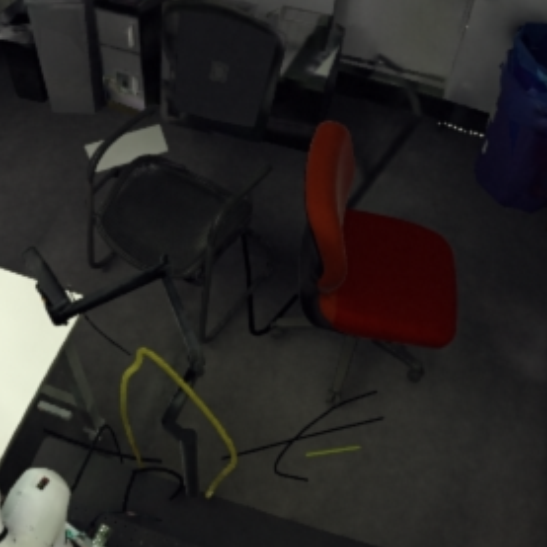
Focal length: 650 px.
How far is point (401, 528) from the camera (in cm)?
223.5
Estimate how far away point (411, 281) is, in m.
2.212
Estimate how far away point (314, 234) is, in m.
1.792
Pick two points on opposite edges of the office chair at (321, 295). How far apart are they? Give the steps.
Physical size ≈ 70.1 cm
Edges: (273, 339), (406, 220)
Size in pixels = √((406 - 273)² + (339 - 220)²) = 178 px
